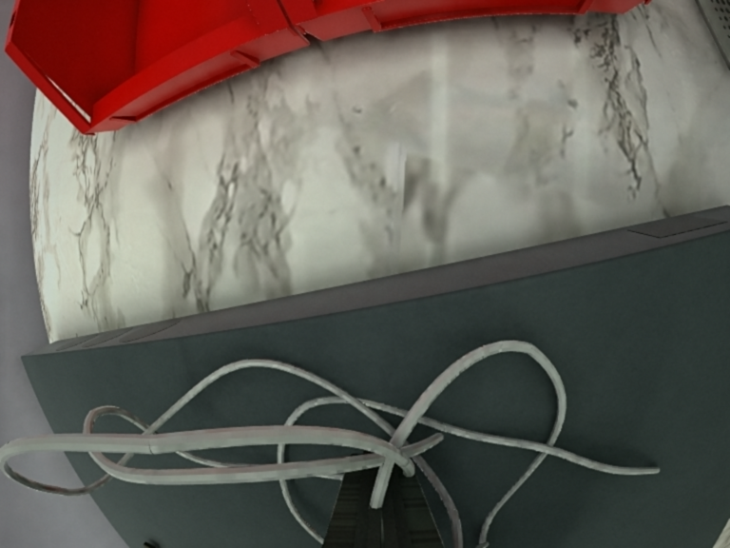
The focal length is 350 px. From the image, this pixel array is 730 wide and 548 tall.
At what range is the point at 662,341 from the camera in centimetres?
6.9

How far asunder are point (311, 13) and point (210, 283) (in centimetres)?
12.2

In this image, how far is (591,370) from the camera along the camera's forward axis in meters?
0.076

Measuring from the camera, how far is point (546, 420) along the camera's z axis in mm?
82

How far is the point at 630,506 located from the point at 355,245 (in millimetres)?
146

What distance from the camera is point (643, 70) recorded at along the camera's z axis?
0.087 metres

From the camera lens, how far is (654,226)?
86mm

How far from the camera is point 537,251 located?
101 mm

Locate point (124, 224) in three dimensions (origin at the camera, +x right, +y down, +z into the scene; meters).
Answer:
(-0.136, -0.028, 0.163)

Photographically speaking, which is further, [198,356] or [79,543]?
[79,543]

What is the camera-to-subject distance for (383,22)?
0.320 ft

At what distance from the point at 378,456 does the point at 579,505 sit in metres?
0.091

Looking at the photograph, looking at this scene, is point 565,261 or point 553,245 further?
point 553,245

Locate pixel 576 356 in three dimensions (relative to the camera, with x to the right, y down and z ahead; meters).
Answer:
(0.054, 0.021, 0.076)

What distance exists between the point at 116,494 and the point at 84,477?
5.6cm

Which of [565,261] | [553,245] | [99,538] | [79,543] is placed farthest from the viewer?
[99,538]

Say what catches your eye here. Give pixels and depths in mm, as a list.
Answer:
- thin white cable [197, 438]: 33 mm

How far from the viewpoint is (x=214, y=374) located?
0.096 meters
